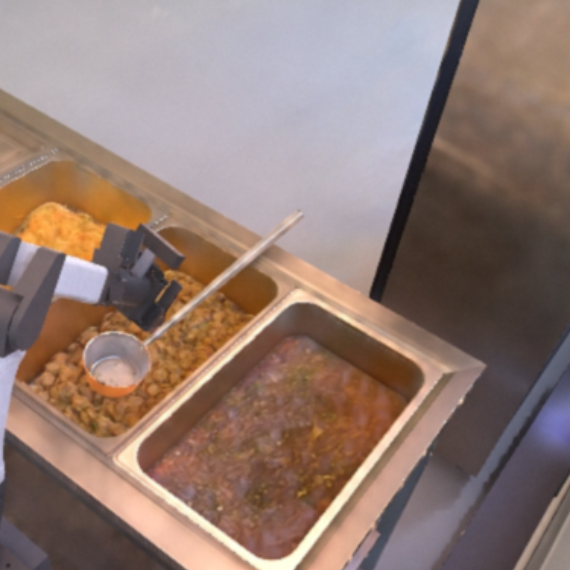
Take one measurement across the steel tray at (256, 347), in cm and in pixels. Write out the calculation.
Actual size ≈ 32.6 cm
Edges: (212, 366), (361, 480)
Apparent size = √((361 - 212)² + (480 - 366)²) = 188 px
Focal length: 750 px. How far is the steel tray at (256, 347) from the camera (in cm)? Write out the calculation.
Distance from the camera = focal length × actual size / apparent size = 750 × 32.6 / 188 = 130.1 cm
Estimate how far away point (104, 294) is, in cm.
109.4
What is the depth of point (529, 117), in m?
1.435
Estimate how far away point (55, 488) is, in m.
1.780
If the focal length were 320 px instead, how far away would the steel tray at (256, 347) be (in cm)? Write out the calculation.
Distance from the camera = focal length × actual size / apparent size = 320 × 32.6 / 188 = 55.5 cm
